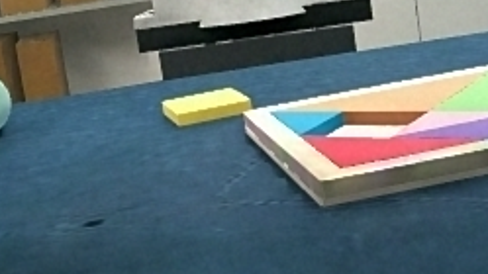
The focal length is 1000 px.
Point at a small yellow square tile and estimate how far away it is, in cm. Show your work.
Pixel: (234, 100)
Opposite edges: (165, 115), (248, 98)
Apparent span = √((248 - 165)² + (115 - 98)²) = 85 px
Actual span ≈ 4.1 cm
Distance from the camera = focal length × actual span / apparent span = 1000 × 4.1 / 85 = 48.2 cm
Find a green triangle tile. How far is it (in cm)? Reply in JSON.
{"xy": [481, 96], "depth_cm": 38.3}
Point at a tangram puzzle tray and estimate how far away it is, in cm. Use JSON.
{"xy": [420, 169], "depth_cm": 31.1}
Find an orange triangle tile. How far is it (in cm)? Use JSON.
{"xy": [408, 98], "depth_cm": 39.8}
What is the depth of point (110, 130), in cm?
46.9
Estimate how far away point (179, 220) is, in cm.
31.8
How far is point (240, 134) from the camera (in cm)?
42.1
